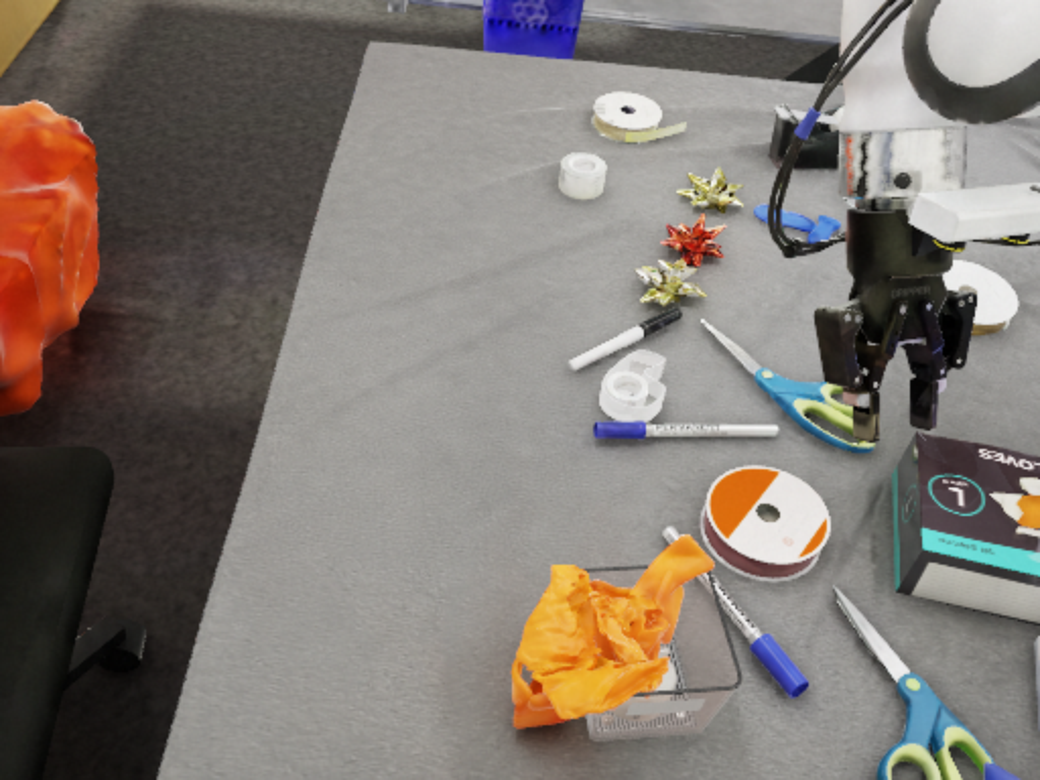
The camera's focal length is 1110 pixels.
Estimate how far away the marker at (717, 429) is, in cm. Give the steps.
True size ~ 11.9 cm
Edges: (645, 429), (777, 429)
Apparent size = 777 - 645 = 132 px
Distance from the camera = focal length * true size / apparent size = 1110 * 11.9 / 132 = 100.1 cm
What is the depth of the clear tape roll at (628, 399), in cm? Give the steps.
True size ~ 5.6 cm
Edges: (601, 382), (663, 387)
Apparent size = sqrt((663 - 601)**2 + (387 - 382)**2) = 62 px
Distance from the camera = focal length * true size / apparent size = 1110 * 5.6 / 62 = 100.3 cm
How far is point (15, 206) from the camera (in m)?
1.75
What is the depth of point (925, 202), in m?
0.72
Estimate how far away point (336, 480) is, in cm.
91.1
